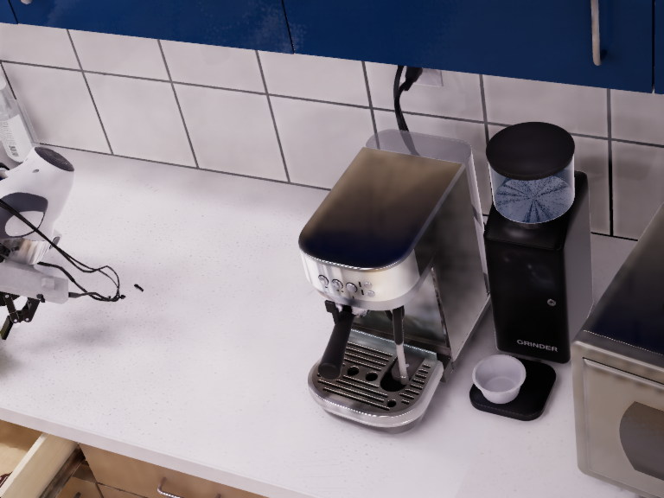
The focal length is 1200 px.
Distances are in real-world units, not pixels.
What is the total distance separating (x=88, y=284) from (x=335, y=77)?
22.49 inches

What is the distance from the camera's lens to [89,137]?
2392mm

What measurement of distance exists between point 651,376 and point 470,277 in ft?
1.432

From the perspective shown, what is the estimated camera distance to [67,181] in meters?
1.828

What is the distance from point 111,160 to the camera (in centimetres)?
238.9

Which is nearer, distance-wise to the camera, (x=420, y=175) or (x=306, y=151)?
(x=420, y=175)

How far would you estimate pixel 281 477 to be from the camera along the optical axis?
5.635 feet

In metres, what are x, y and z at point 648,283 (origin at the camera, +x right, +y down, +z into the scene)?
(0.398, 0.043, 1.502)

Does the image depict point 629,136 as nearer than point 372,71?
Yes

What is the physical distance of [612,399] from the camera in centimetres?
146.9

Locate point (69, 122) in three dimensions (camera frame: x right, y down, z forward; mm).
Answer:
(-524, -253, 2386)

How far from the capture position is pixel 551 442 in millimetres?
1682

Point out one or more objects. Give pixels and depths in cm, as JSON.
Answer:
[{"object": "filter holder", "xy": [341, 335], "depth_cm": 162.7}, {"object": "black coffee grinder", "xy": [534, 300], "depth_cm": 171.5}, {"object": "grinder hopper lid", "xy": [513, 154], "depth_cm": 161.2}]

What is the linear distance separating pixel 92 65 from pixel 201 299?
53.1 centimetres

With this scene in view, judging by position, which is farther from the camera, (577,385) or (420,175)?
(420,175)

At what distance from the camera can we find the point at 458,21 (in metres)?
1.346

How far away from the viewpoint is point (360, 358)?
180.6 cm

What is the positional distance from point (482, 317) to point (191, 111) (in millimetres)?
698
